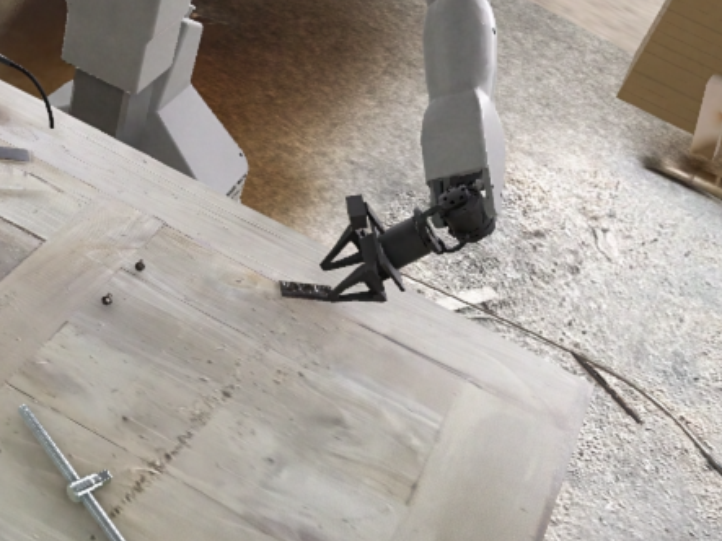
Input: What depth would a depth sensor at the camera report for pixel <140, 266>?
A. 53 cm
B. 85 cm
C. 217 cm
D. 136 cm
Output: D.
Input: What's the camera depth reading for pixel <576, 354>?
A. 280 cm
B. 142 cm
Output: A.
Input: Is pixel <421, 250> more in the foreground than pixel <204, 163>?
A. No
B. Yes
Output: B.
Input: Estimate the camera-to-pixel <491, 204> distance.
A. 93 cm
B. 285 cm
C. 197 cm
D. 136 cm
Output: D.
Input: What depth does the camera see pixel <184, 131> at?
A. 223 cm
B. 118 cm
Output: A.
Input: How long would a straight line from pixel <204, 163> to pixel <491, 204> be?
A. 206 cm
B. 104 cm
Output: B.
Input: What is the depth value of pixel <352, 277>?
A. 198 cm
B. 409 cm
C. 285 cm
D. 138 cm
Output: D.
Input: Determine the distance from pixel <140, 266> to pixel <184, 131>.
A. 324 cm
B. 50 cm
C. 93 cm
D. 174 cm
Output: C.
